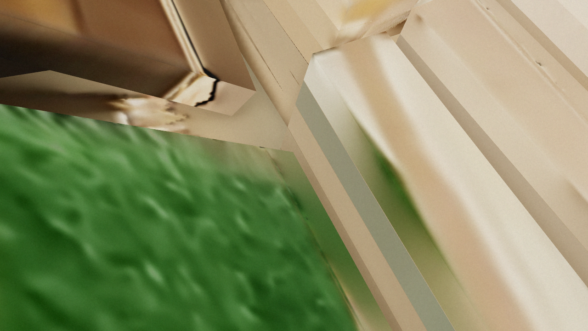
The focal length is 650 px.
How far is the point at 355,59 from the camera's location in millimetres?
267

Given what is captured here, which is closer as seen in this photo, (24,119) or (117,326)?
(117,326)

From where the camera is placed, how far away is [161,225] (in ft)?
0.62

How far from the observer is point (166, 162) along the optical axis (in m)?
0.21

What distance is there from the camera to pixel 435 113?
259 millimetres

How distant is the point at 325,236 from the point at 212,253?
6.6 centimetres

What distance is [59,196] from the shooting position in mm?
170

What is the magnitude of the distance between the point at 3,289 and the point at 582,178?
0.650 ft

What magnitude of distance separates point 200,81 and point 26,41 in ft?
0.27

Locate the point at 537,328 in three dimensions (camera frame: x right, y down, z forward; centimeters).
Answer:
(7.8, 5.2, 21.0)

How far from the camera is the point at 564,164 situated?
243 millimetres

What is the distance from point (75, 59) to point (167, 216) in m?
0.10

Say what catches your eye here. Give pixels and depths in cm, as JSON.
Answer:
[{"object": "wooden plank", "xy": [507, 287], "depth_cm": 21.6}]

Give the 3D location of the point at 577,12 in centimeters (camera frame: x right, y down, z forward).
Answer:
(11.7, -6.4, 27.0)

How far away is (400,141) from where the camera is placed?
245mm

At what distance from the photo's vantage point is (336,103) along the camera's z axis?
256 millimetres

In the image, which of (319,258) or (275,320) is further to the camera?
(319,258)

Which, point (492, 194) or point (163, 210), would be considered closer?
point (163, 210)
